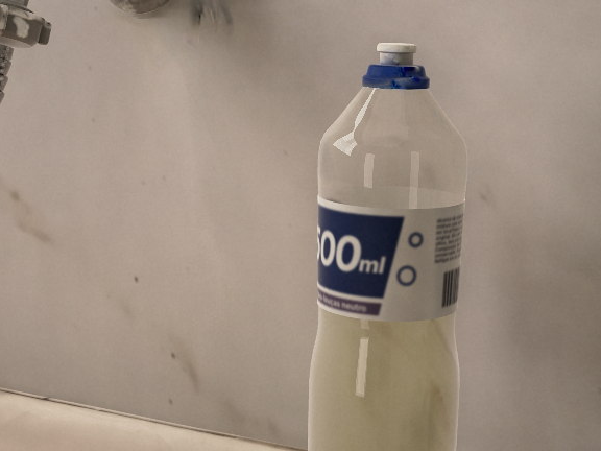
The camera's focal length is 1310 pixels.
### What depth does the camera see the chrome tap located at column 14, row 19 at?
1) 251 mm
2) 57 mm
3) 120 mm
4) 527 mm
4) 527 mm

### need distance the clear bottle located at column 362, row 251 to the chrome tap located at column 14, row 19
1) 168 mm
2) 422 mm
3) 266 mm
1) 168 mm

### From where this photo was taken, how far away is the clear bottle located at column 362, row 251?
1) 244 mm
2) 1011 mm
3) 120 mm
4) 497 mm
4) 497 mm

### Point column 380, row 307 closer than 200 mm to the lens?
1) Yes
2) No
2) No

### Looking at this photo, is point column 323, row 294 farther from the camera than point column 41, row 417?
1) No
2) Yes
1) No

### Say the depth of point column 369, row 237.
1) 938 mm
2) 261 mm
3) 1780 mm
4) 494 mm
4) 494 mm

